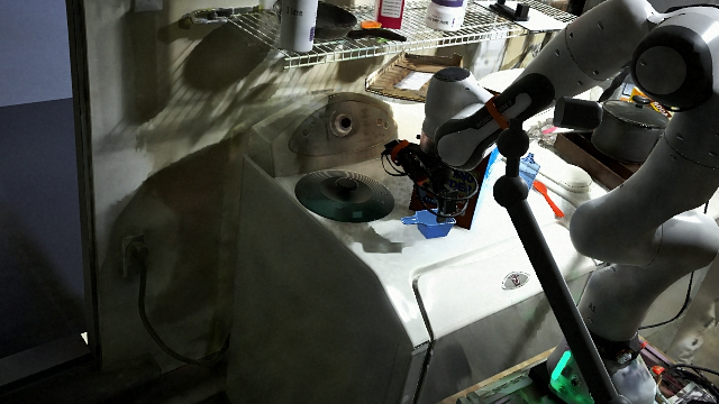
How far is the black frying pan near (343, 20) from me, looking through this camera (feet)? -> It's about 5.7 ft away.
From the camera's point of view, which is nearer: pixel (566, 81) or the white jar near (442, 12)? -> Pixel (566, 81), I think.
How far does the dark green disc near (331, 186) lie from the point of view of this shot (feet)? -> It's 5.3 ft away.
Camera distance of pixel (533, 83) (feet)? -> About 3.5 ft from the camera.
Which is more close to camera, pixel (117, 378) or pixel (297, 309)? -> pixel (297, 309)
Is the camera more than 6 ft away from pixel (437, 83)? (yes/no) -> No
Which one's further back, pixel (357, 228) or pixel (590, 35)? -> My answer is pixel (357, 228).
